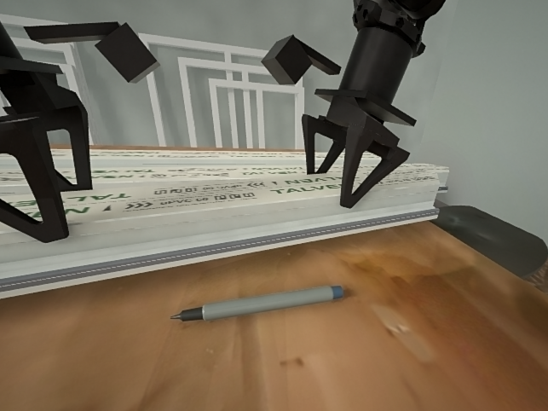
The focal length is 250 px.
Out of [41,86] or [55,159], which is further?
[55,159]

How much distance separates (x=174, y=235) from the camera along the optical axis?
230 mm

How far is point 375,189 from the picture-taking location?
27.3cm

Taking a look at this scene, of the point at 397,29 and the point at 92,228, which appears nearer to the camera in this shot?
the point at 92,228

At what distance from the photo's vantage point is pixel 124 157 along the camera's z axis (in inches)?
20.53

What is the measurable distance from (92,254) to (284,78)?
20.7 cm

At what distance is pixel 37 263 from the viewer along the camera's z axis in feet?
0.68

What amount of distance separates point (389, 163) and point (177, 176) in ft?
1.00

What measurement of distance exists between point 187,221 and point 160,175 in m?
0.22

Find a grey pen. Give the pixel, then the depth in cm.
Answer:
(246, 306), 18.9 cm

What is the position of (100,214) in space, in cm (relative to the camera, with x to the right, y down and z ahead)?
(-12.4, 1.2, 22.2)

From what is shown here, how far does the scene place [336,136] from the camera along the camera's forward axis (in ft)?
1.07

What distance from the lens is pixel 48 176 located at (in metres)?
0.18

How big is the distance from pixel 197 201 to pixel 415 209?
243mm

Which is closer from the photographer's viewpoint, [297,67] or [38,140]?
[38,140]

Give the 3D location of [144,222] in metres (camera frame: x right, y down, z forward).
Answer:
(-0.094, 0.017, 0.219)

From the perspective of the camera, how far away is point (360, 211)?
0.28 metres

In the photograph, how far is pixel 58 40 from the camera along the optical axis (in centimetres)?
20.8
